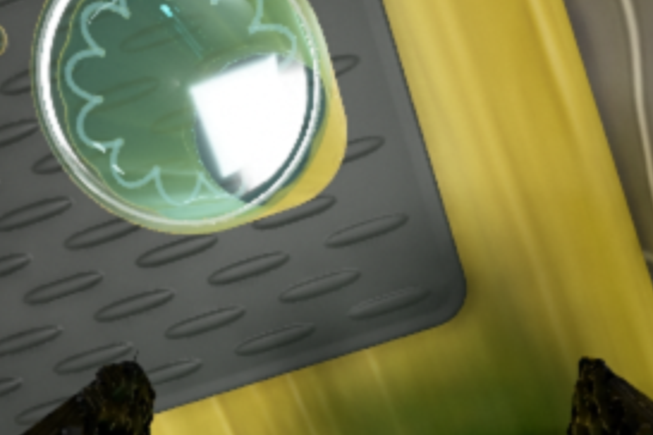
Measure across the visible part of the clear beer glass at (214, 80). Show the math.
Real size: about 7.2 cm
Edge pixels: (31, 68), (336, 89)
Apparent size = sqrt((336 - 31)^2 + (89 - 68)^2) = 306 px
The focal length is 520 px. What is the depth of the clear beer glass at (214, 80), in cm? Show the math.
Depth = focal length * real size / apparent size = 520 * 7.2 / 306 = 12.2 cm
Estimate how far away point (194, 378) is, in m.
0.279
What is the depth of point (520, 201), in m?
0.268
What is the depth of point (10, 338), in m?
0.275
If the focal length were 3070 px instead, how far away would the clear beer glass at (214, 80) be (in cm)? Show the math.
Depth = focal length * real size / apparent size = 3070 * 7.2 / 306 = 72.2 cm
